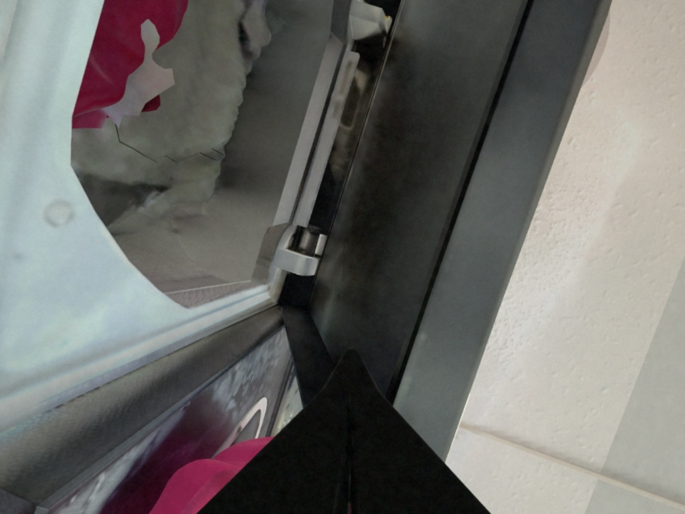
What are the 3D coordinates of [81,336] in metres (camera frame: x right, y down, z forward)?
(-0.113, 0.035, 0.126)

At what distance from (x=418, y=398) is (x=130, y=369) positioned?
15.5 centimetres

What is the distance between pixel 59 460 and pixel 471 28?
0.271 m

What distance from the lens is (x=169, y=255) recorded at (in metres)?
0.397

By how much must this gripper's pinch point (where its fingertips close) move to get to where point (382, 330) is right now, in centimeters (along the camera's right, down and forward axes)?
(2.0, 0.1, 5.4)

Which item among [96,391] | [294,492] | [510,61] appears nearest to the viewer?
[294,492]

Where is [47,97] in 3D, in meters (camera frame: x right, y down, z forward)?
(-0.090, -0.049, 0.089)

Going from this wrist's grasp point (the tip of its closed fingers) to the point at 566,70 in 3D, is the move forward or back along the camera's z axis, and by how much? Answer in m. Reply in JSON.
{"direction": "back", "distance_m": 0.023}

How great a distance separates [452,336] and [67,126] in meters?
0.143

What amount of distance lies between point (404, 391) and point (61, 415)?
13.3 cm

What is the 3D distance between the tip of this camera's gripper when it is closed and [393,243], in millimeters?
92

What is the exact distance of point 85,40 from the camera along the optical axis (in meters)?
0.094

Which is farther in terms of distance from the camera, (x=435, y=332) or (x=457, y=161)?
(x=457, y=161)

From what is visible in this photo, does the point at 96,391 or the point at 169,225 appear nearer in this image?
the point at 96,391

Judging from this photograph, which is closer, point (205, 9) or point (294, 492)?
point (294, 492)

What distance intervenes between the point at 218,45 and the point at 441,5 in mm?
379

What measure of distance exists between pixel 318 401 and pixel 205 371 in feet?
0.442

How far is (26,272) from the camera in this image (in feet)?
0.322

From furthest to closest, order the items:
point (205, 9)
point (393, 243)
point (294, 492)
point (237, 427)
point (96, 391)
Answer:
point (205, 9) > point (237, 427) > point (393, 243) > point (96, 391) > point (294, 492)

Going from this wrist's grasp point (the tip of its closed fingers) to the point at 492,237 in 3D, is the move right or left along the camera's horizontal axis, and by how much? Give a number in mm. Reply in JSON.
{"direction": "right", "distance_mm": 43}

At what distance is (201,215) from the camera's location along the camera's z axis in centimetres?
47.6

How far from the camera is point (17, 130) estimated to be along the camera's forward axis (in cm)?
8.4

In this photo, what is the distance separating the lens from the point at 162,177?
17.90 inches

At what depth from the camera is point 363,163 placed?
0.304 m

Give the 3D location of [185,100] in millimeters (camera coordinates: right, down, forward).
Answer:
(-244, -243, 452)

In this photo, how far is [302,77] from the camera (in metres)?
0.460

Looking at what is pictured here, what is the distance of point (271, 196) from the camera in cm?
47.0
